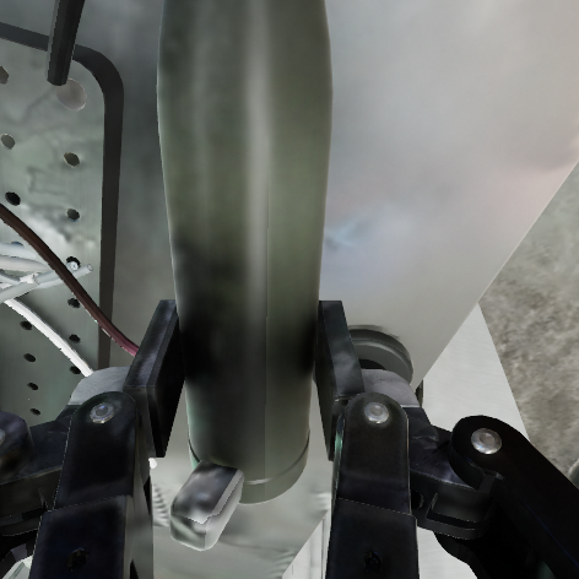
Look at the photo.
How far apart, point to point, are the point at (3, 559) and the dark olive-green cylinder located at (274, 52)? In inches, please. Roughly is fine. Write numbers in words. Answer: Four inches
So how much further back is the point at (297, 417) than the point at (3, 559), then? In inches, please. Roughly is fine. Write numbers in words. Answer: Two inches
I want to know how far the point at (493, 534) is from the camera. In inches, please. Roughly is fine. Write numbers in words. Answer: Four inches
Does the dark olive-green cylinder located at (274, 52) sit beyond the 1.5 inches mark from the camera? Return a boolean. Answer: True
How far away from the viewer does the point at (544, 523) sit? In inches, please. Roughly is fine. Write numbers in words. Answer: Three inches
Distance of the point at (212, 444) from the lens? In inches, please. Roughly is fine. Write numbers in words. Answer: Five inches
